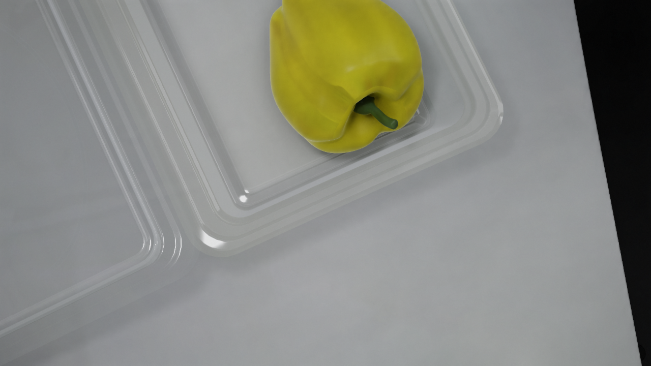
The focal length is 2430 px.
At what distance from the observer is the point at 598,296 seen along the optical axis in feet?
4.24

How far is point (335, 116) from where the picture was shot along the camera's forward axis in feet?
4.07

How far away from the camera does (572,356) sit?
1284 mm

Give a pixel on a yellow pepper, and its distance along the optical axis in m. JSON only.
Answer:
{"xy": [314, 102], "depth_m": 1.239}

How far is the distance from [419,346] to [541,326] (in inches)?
2.59

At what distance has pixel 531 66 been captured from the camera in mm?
1314

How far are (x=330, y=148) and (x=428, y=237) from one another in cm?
7.6

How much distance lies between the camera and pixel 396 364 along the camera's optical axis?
4.203 ft

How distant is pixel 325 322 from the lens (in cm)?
128.4

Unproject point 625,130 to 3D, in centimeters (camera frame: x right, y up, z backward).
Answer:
(20.5, 3.6, -166.1)

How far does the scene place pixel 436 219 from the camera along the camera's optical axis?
4.254 feet

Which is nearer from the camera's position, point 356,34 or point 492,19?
point 356,34

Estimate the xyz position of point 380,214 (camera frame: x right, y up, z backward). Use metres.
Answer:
(0.029, -0.017, -1.296)

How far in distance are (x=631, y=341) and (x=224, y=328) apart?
0.21 metres

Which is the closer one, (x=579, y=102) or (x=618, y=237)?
(x=579, y=102)

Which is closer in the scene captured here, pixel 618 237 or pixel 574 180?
pixel 574 180

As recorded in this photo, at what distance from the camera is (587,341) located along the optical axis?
1.29 metres

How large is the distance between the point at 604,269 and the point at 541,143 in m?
0.08
